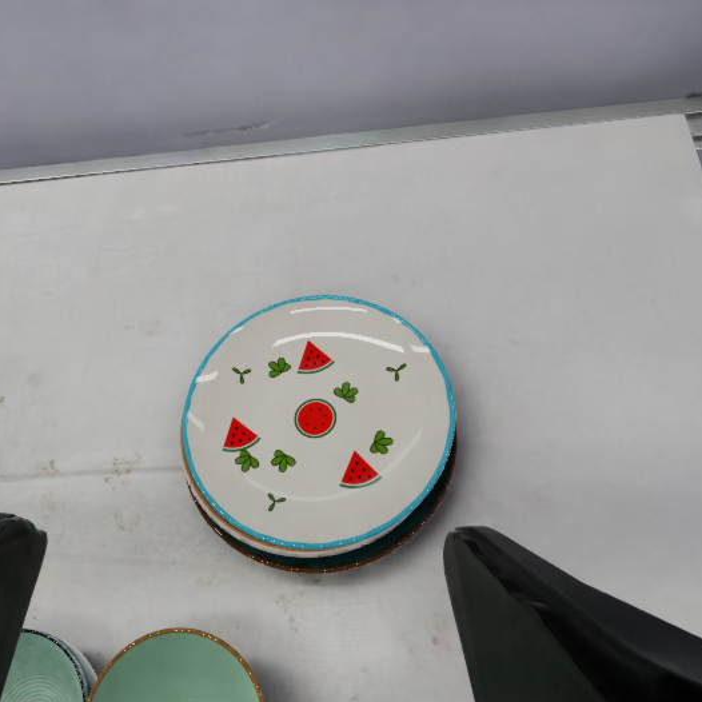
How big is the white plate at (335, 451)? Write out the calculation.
Actual span ≈ 20.7 cm
Edge pixels: (182, 422), (454, 422)
Span in pixels = 454 − 182 = 272 px
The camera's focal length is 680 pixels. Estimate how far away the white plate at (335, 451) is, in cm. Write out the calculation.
Depth = focal length × actual span / span in pixels = 680 × 20.7 / 272 = 51.8 cm
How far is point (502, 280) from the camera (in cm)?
60.0
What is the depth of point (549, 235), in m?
0.612
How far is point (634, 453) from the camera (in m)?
0.509
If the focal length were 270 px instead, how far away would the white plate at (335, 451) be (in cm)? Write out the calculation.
Depth = focal length × actual span / span in pixels = 270 × 20.7 / 272 = 20.5 cm
